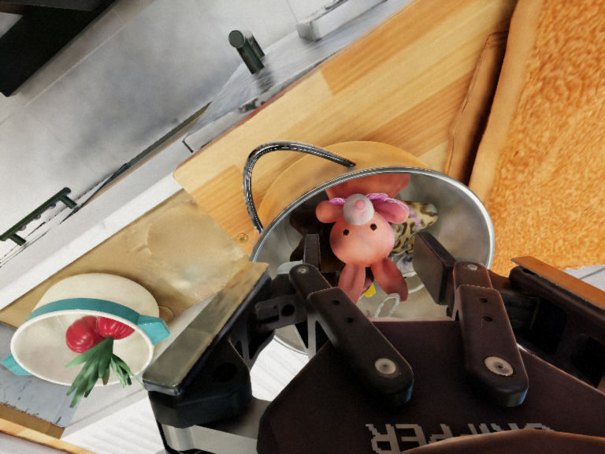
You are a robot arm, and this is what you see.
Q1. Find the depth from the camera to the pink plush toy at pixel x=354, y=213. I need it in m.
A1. 0.15 m

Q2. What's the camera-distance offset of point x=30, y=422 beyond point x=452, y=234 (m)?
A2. 0.14 m

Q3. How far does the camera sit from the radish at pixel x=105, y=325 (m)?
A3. 0.32 m

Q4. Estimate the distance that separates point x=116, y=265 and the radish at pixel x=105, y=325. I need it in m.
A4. 0.06 m

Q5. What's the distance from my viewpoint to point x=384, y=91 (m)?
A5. 0.17 m

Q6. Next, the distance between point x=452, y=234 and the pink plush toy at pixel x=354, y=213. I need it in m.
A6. 0.08 m

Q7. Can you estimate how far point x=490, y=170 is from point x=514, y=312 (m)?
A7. 0.10 m

